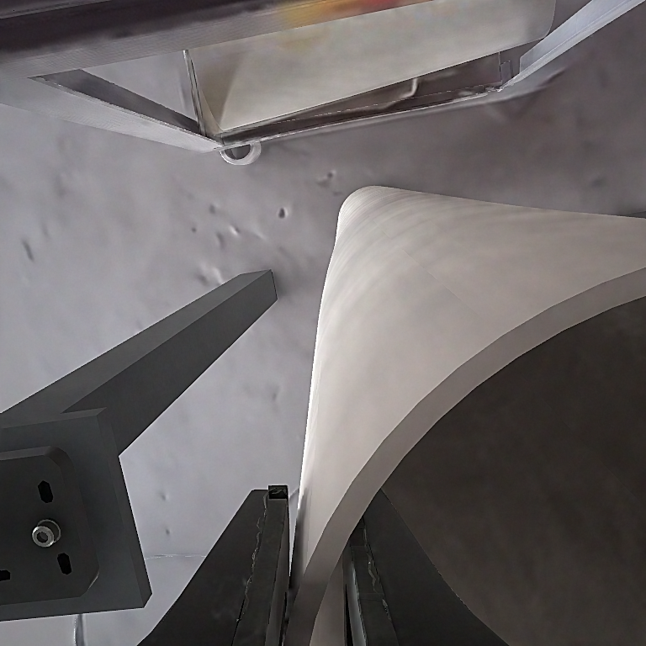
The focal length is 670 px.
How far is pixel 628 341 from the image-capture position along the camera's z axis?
228mm

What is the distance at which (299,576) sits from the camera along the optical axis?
0.236 feet

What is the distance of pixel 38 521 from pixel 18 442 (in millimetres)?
47

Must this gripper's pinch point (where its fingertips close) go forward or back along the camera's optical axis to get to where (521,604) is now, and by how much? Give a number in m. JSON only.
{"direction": "forward", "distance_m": 0.083}

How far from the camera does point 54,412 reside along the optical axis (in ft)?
1.43

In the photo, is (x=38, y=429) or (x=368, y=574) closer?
(x=368, y=574)

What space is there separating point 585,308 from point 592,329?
0.21 metres

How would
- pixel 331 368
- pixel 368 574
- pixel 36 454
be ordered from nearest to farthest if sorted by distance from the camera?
pixel 368 574, pixel 331 368, pixel 36 454

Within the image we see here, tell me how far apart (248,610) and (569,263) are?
0.167ft

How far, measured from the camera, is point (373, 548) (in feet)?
0.24

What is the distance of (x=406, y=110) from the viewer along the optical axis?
1.01m

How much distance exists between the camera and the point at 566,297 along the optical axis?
65 millimetres

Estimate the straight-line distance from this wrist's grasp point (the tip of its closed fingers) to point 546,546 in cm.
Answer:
13.4

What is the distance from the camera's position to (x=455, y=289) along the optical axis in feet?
0.31

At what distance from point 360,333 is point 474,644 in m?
0.07

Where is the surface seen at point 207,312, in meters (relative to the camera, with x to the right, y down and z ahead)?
(-0.133, -0.012, 0.769)

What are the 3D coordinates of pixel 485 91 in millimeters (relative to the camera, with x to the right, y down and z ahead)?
(244, -348, 1004)

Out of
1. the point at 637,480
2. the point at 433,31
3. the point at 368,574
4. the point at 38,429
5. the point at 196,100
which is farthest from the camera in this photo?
the point at 196,100

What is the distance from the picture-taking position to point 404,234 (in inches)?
7.33

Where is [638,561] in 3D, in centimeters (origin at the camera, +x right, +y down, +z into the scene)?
(8.5, 6.4, 18.0)

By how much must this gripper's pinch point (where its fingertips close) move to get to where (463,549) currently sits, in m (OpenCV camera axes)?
(0.044, 0.041, 0.109)

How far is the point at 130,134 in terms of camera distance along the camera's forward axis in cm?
70.2

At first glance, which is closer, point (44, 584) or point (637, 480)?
point (637, 480)

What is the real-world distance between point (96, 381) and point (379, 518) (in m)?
0.46

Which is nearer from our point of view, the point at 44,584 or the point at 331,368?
the point at 331,368

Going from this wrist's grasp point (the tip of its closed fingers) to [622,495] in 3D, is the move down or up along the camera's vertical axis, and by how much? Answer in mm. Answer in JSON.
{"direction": "down", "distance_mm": 24}

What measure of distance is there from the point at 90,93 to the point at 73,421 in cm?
38.4
